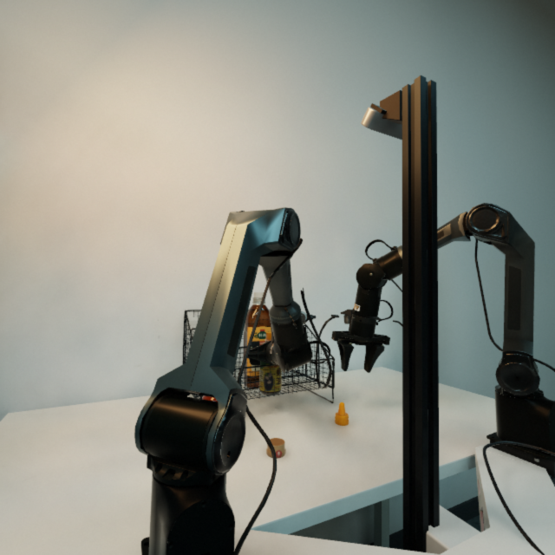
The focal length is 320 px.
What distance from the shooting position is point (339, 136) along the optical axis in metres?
1.246

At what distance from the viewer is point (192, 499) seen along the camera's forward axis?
0.909 ft

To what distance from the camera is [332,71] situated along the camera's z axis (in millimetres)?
1240

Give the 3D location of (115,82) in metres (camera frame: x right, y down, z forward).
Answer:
(-0.448, -0.539, 0.897)

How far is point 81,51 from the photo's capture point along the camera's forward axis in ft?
2.827

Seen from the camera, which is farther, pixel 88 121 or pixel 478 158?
pixel 478 158

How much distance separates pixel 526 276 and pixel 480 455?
0.327 meters

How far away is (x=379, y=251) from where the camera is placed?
132.0 cm

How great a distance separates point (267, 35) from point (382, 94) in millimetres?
536

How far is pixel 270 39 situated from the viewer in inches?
44.17

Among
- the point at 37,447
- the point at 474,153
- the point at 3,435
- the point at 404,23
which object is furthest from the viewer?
the point at 474,153

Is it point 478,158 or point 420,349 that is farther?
point 478,158

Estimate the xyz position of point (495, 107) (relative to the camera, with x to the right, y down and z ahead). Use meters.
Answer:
(1.163, -0.909, 1.728)

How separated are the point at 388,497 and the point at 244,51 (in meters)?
1.266

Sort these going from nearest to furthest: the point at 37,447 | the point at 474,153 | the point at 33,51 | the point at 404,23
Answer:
the point at 37,447
the point at 33,51
the point at 404,23
the point at 474,153

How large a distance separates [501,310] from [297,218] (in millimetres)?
1687

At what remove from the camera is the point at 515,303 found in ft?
1.923

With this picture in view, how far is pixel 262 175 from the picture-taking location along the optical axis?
1.092 metres

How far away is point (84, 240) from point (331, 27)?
3.901ft

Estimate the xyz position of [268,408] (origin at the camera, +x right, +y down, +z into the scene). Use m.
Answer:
(-0.023, 0.333, 0.821)

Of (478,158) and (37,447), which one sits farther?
(478,158)

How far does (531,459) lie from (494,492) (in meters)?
0.143

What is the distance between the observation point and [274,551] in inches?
13.89
